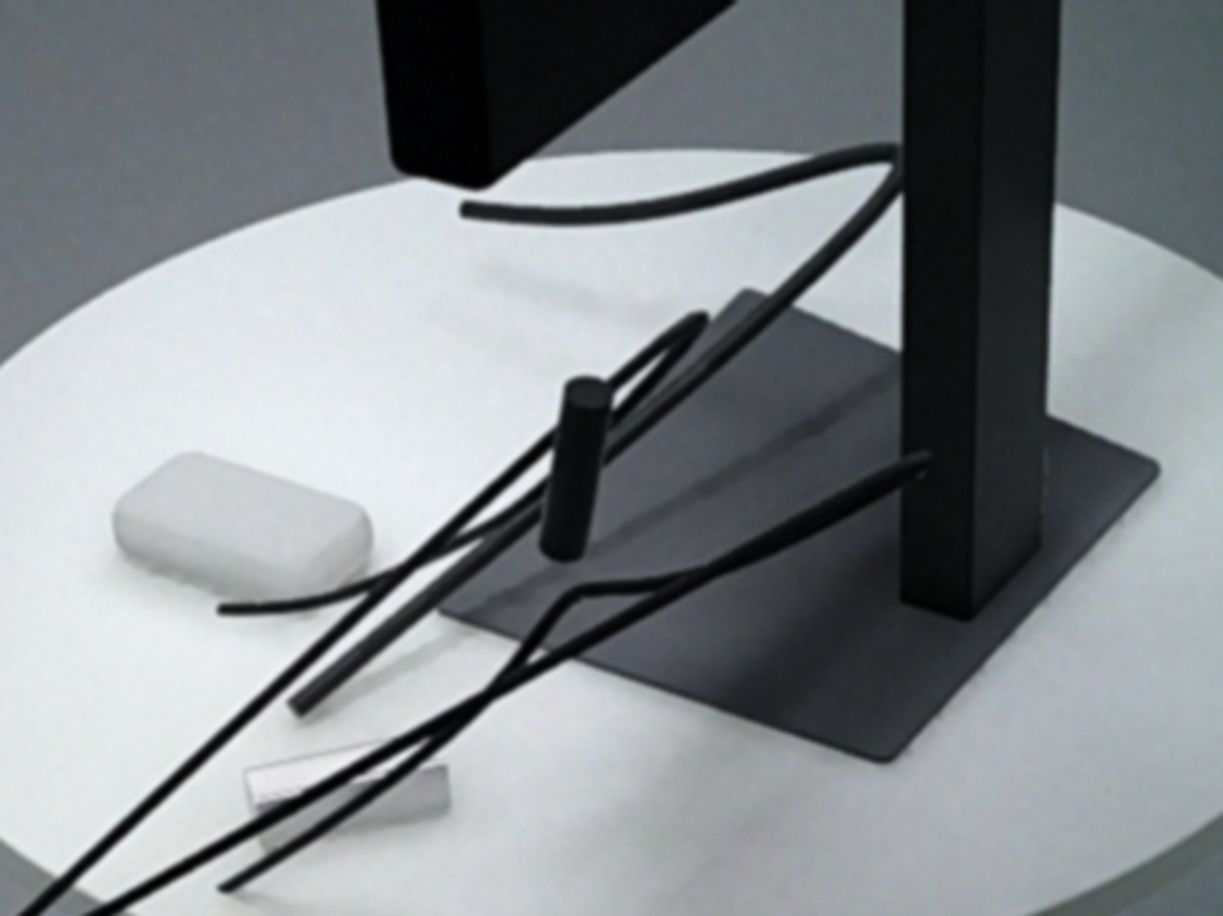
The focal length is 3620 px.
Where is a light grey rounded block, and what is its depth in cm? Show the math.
Position in the image: (206, 511)
Opposite edges: (125, 491), (357, 568)
Span in pixels = √((357 - 125)² + (568 - 491)²) = 244 px
Real span ≈ 10.1 cm
Distance = focal length × real span / span in pixels = 3620 × 10.1 / 244 = 149.8 cm
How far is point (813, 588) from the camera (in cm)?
136.8
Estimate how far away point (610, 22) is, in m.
1.065
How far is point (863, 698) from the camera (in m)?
1.308
